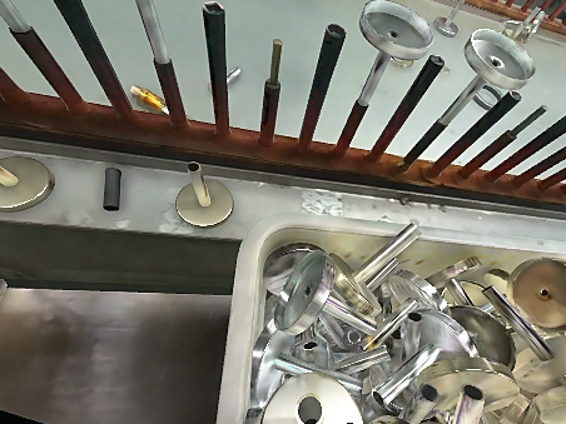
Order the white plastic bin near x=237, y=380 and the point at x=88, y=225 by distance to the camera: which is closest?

the white plastic bin near x=237, y=380

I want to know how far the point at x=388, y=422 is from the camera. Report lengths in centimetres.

14 centimetres

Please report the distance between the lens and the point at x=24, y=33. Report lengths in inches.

10 inches

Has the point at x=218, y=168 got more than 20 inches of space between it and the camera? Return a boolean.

false

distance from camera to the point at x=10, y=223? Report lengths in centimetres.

30 centimetres

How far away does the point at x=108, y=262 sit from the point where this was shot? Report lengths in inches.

16 inches

